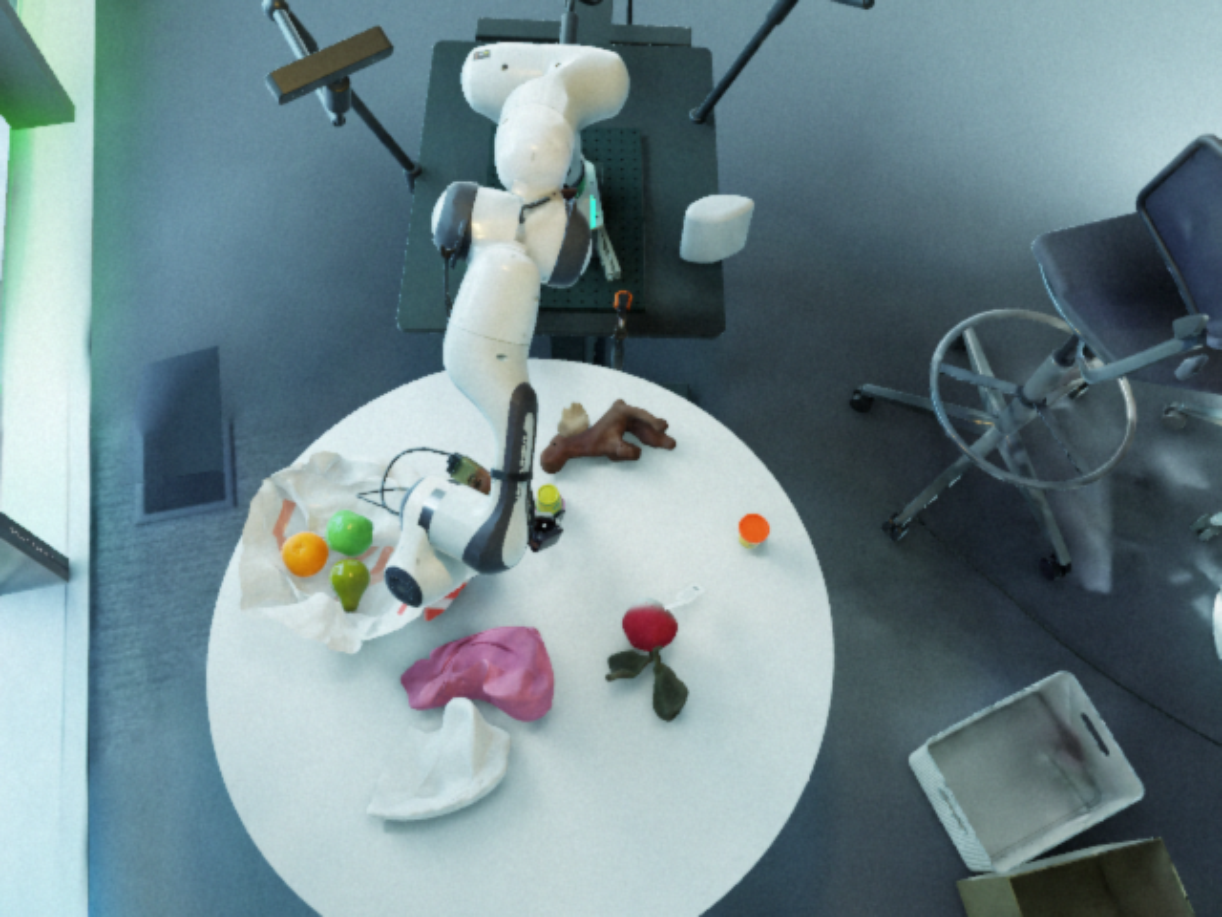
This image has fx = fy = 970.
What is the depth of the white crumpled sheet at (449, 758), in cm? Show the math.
Actual size ≈ 22.3 cm
Opposite edges: (366, 811), (499, 728)
Size in the image = √((499 - 366)² + (811 - 728)²) = 157 px
Distance = focal length × actual size / size in the image = 970 × 22.3 / 157 = 137.8 cm
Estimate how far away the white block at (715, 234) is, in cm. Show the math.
Actual size ≈ 12.9 cm
Opposite edges: (712, 261), (721, 194)
Size in the image = √((721 - 712)² + (261 - 194)²) = 68 px
Distance = focal length × actual size / size in the image = 970 × 12.9 / 68 = 184.0 cm
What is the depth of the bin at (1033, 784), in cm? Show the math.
Actual size ≈ 41.6 cm
Opposite edges: (941, 820), (1107, 729)
Size in the image = √((1107 - 941)² + (820 - 729)²) = 189 px
Distance = focal length × actual size / size in the image = 970 × 41.6 / 189 = 213.5 cm
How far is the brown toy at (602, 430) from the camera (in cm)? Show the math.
Actual size ≈ 20.5 cm
Opposite edges: (549, 439), (666, 420)
Size in the image = √((666 - 549)² + (439 - 420)²) = 119 px
Distance = focal length × actual size / size in the image = 970 × 20.5 / 119 = 167.1 cm
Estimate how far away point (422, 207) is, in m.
1.888
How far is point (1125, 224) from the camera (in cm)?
206.0
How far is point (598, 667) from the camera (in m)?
1.553
